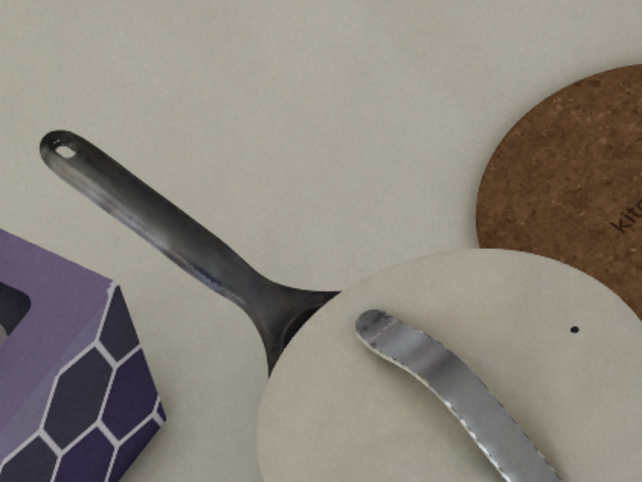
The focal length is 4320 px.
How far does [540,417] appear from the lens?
6.897ft

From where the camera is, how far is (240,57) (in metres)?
2.438

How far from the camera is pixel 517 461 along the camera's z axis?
6.802 ft

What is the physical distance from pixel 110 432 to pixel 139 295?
0.400 feet

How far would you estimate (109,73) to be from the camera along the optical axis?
8.029ft

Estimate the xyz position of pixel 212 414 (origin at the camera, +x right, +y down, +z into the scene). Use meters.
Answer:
(-0.058, 0.092, 2.294)

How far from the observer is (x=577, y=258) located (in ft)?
7.552

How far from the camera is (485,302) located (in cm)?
214.9

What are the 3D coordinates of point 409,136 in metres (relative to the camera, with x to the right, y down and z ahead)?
(0.049, -0.058, 2.384)

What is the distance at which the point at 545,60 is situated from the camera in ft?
7.872

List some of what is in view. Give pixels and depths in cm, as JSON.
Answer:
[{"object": "white cookware", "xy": [417, 438], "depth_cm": 210.7}]

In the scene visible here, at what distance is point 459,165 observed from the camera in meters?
2.366

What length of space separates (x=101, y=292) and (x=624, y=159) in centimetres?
31.7

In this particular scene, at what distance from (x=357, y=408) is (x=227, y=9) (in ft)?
1.329
